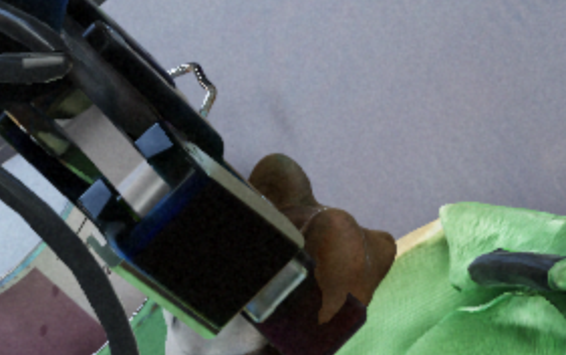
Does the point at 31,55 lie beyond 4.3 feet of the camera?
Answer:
no
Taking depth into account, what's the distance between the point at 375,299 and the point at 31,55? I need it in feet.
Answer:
1.0 feet
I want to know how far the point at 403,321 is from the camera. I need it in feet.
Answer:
4.1 feet
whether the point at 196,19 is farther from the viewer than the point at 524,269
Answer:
yes
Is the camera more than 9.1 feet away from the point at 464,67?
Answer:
no
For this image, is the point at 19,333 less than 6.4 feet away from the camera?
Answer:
yes
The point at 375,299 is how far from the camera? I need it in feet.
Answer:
4.1 feet
